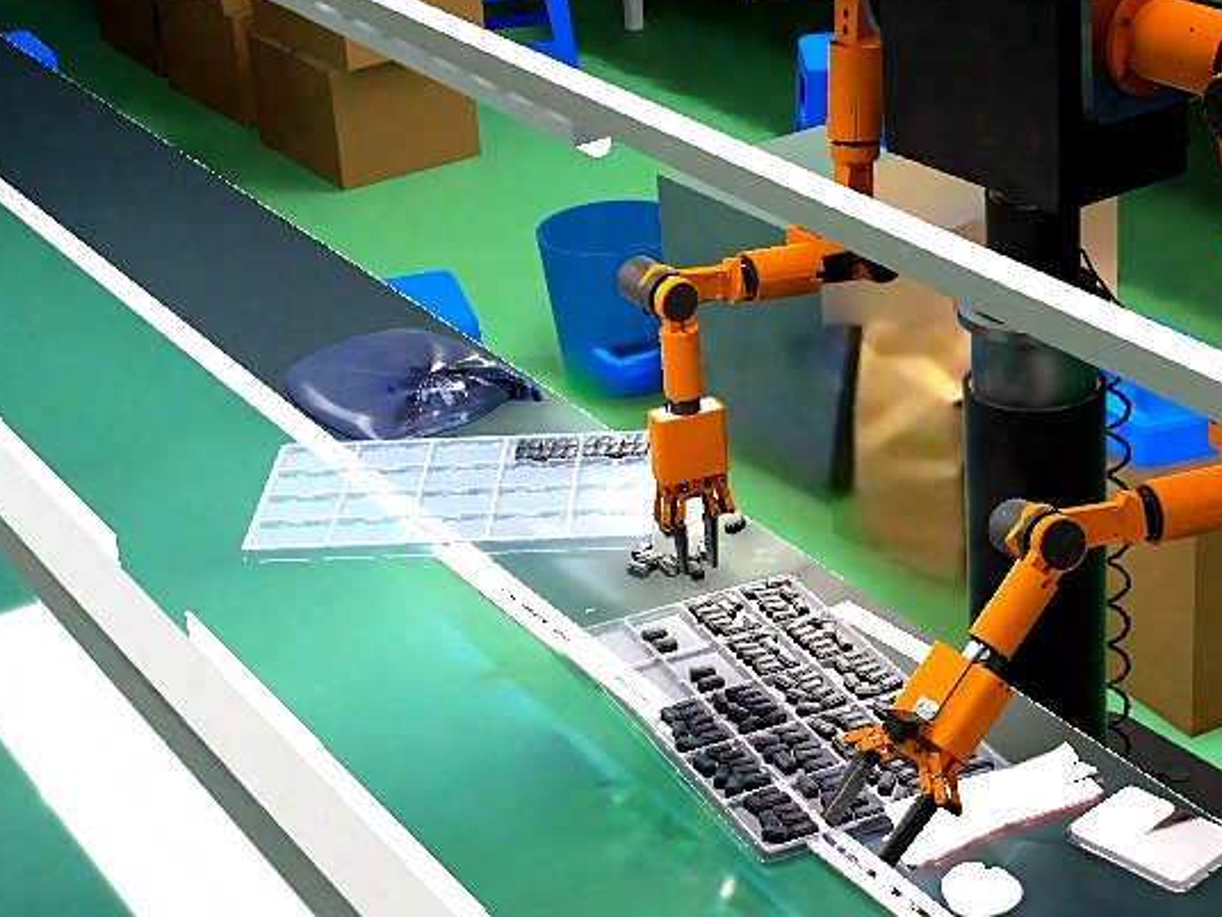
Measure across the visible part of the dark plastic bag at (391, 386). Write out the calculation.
True span ≈ 28.7 cm
Endpoints: (297, 405), (502, 365)
Apparent span = √((502 − 297)² + (405 − 365)²) = 209 px
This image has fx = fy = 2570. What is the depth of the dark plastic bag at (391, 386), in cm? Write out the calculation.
Depth = focal length × true span ÷ apparent span = 2570 × 28.7 ÷ 209 = 352.9 cm
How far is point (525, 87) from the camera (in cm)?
213.8
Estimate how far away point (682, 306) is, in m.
2.855
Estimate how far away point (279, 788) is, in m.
1.203
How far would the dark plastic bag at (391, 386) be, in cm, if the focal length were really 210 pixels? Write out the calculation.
Depth = focal length × true span ÷ apparent span = 210 × 28.7 ÷ 209 = 28.8 cm
